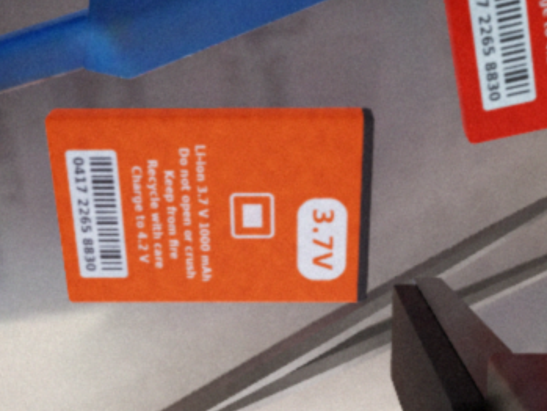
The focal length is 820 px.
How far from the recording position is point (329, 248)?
0.14m

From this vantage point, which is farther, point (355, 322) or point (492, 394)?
point (355, 322)

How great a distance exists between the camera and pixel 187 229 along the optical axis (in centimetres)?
13.7

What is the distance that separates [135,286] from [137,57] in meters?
0.04

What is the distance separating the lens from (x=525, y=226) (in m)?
0.14

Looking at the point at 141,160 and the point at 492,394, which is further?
the point at 141,160

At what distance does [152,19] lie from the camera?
11.6 centimetres

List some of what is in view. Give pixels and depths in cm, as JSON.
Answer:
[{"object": "grey tweezers", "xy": [318, 352], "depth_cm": 14.6}, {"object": "orange phone battery", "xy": [243, 181], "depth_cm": 13.3}]

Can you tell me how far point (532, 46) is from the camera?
0.12 metres

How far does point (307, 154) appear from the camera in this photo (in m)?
0.13

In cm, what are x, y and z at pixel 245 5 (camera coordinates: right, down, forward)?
(-0.4, -2.8, 11.6)

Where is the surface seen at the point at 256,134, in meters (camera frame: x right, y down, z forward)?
(-0.003, -0.011, 0.130)

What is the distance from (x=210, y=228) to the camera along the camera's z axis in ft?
0.45

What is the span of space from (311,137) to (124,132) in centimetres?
2.9

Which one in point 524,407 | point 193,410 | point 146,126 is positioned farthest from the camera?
point 193,410

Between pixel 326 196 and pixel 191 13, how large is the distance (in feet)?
0.12

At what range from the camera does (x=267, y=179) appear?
13.3 centimetres

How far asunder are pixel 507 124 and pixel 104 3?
6.3 centimetres
